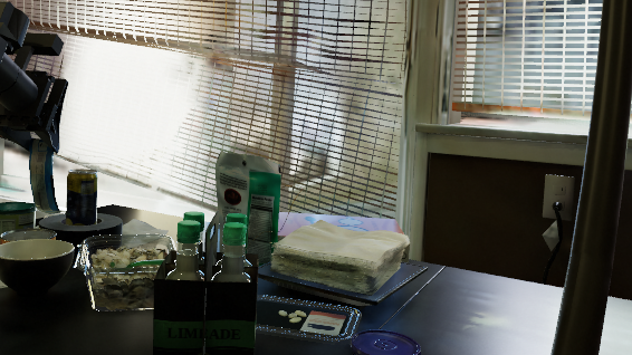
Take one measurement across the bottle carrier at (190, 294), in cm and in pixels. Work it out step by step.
Physical size ≈ 11.0 cm
Edge pixels: (154, 293), (256, 296)
Apparent size = √((256 - 154)² + (296 - 293)²) = 102 px
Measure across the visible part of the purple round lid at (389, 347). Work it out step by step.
Physical size ≈ 8.8 cm
Edge pixels: (350, 347), (420, 347)
Apparent size = 420 - 350 = 70 px
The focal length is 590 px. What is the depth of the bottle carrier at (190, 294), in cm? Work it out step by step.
Depth = focal length × physical size / apparent size = 590 × 11.0 / 102 = 63.6 cm
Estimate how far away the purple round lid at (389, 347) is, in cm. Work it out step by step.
Depth = focal length × physical size / apparent size = 590 × 8.8 / 70 = 74.2 cm
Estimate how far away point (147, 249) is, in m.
0.962
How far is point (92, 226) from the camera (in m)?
1.112
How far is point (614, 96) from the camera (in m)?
0.063
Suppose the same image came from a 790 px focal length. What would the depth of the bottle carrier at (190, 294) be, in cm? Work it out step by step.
Depth = focal length × physical size / apparent size = 790 × 11.0 / 102 = 85.2 cm
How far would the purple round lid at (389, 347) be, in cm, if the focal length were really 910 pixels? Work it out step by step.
Depth = focal length × physical size / apparent size = 910 × 8.8 / 70 = 114.4 cm
